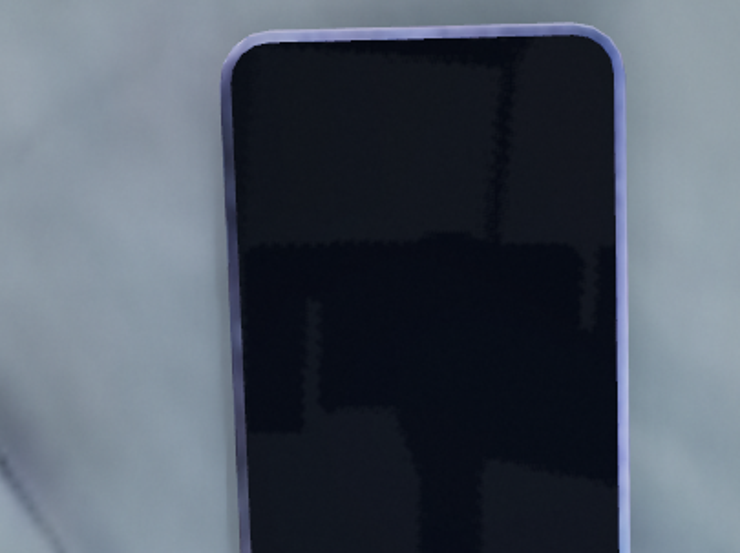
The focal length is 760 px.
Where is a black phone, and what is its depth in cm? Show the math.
Location: (386, 351)
Edges: (232, 354), (628, 350)
Apparent size = sqrt((628 - 232)^2 + (354 - 350)^2) = 396 px
True size: about 7.6 cm
Distance from the camera = focal length * true size / apparent size = 760 * 7.6 / 396 = 14.6 cm
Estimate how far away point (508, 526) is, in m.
0.147
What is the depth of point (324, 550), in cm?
14.8
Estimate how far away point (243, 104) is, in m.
0.142
